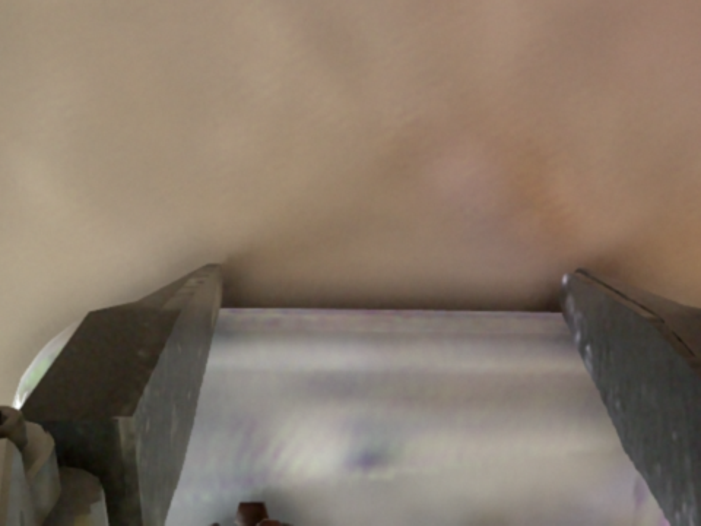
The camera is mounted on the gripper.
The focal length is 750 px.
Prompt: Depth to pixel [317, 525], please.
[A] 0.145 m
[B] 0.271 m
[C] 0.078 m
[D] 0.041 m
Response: [A]

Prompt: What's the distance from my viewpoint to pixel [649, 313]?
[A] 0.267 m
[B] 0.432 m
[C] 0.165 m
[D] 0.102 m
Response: [D]

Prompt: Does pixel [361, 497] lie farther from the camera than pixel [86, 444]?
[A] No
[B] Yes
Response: [B]

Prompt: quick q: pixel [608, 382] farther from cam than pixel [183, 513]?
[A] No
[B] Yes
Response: [A]

